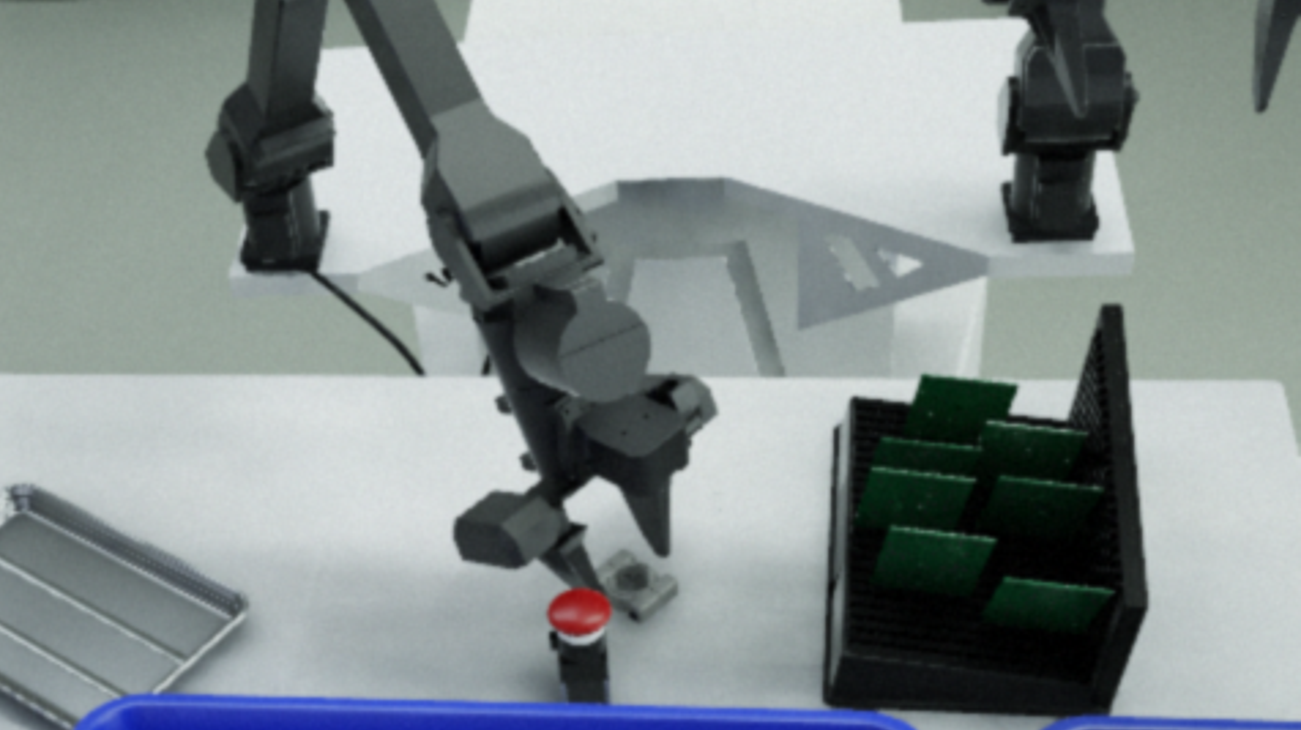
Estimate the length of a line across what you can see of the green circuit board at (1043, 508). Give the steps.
True size ≈ 5.9 cm
Edge pixels: (987, 502), (1087, 514)
Size in pixels = sqrt((1087 - 987)^2 + (514 - 502)^2) = 101 px
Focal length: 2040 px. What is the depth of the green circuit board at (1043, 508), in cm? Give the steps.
Depth = focal length * true size / size in pixels = 2040 * 5.9 / 101 = 119.2 cm
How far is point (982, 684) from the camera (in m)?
1.198
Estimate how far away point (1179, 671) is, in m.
1.210
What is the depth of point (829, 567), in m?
1.284
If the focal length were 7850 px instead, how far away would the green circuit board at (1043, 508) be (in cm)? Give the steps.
Depth = focal length * true size / size in pixels = 7850 * 5.9 / 101 = 458.6 cm
